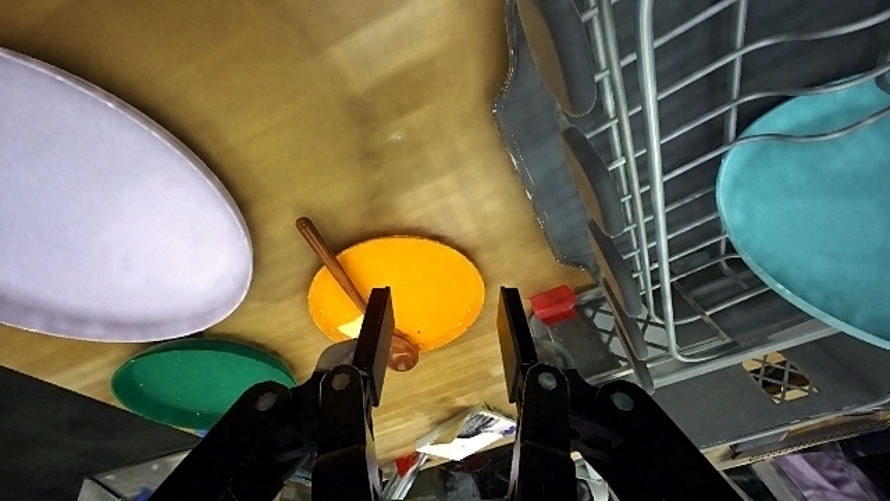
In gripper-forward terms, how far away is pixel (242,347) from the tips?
12.6cm.
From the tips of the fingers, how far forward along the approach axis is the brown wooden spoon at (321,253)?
11.6cm.
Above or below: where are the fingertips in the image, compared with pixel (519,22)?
Below.
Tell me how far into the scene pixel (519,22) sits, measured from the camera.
17.6cm.
